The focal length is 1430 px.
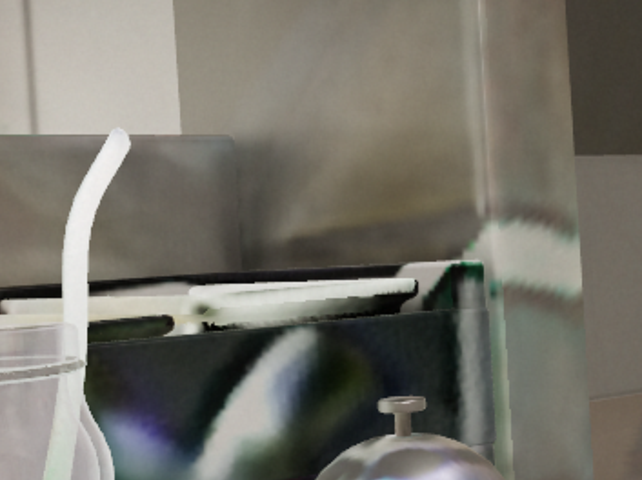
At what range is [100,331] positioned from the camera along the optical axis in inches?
15.05

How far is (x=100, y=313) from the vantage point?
449 millimetres

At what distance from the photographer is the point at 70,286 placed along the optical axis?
0.327 meters

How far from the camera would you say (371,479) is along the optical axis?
336 mm

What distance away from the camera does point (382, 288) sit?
444 mm

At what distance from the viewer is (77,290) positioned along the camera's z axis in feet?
1.078
